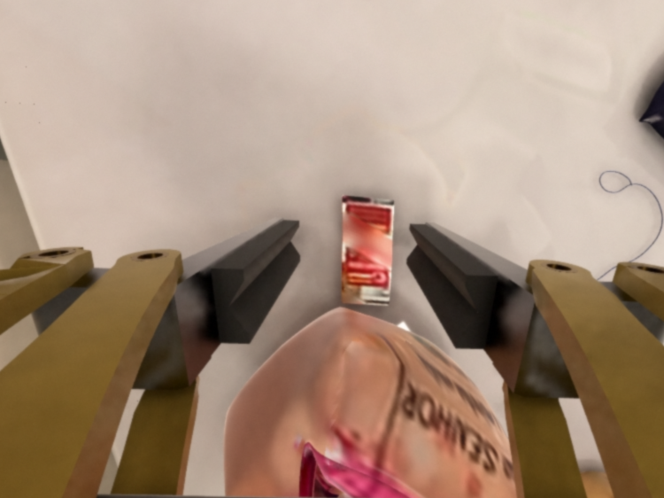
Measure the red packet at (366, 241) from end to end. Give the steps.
True size: about 6.1 cm
Endpoints: (364, 304), (368, 197)
Size in the image = sqrt((368 - 364)^2 + (304 - 197)^2) = 107 px
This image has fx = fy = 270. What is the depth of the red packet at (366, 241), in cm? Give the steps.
Depth = focal length * true size / size in the image = 270 * 6.1 / 107 = 15.4 cm
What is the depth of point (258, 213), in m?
0.16
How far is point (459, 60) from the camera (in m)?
0.15
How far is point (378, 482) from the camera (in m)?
0.07
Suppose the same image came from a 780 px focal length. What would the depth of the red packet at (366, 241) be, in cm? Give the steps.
Depth = focal length * true size / size in the image = 780 * 6.1 / 107 = 44.5 cm
